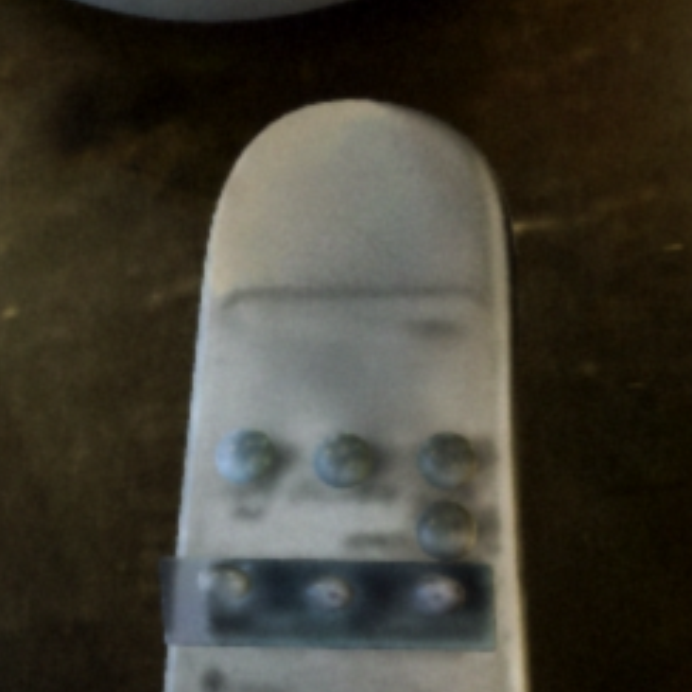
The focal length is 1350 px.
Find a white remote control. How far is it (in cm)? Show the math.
Position in the image: (389, 401)
Endpoints: (182, 510), (521, 510)
Span in the image = 521 - 182 = 339 px
Physical span ~ 4.1 cm
Depth = focal length * physical span / span in the image = 1350 * 4.1 / 339 = 16.3 cm
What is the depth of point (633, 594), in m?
0.226
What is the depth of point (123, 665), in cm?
23.5
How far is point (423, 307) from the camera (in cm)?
16.4
